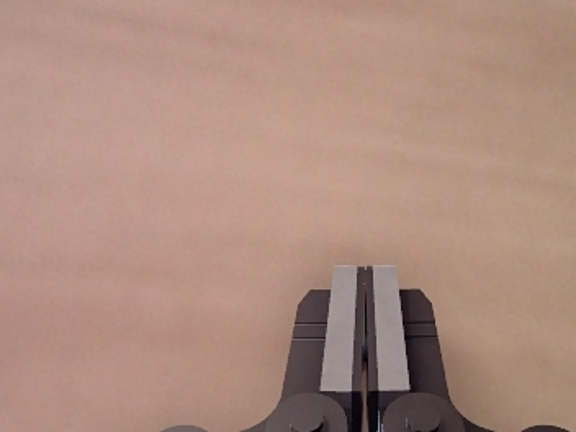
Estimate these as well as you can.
Of the spot at [355, 427] and the spot at [432, 17], the shallower in depth is the spot at [355, 427].
The straight-line distance between the spot at [175, 76] and the spot at [432, 17] is 0.083m.
The distance from the camera to the spot at [203, 285] is 0.133m.
The depth at the spot at [25, 207] is 0.134m.
From the lens, the spot at [175, 76] is about 0.151m away.
Looking through the camera, the spot at [197, 367] is about 0.127m away.
A straight line from the spot at [355, 427] to the spot at [197, 367] would be 0.049m long.
